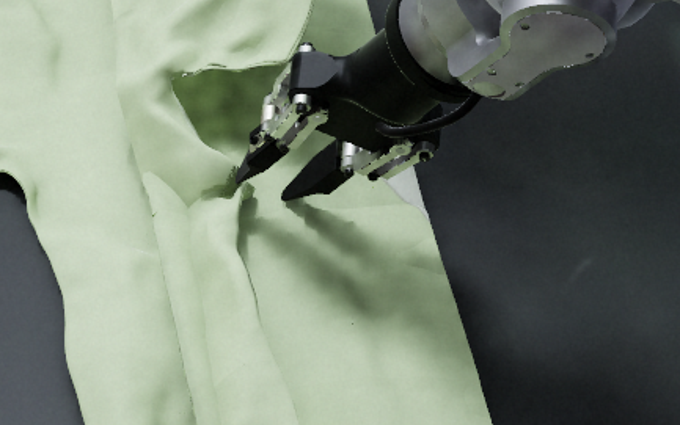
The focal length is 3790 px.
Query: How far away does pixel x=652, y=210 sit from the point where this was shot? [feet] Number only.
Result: 7.1
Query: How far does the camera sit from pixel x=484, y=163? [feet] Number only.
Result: 7.1
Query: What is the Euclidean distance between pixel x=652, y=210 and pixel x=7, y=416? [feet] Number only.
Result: 1.3
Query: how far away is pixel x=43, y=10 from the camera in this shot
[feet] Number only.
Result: 7.4
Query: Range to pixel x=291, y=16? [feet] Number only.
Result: 7.0
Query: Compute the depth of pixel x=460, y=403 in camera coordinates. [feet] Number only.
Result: 6.6
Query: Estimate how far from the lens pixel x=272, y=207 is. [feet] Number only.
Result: 7.0
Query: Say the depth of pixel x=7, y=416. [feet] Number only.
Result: 6.6
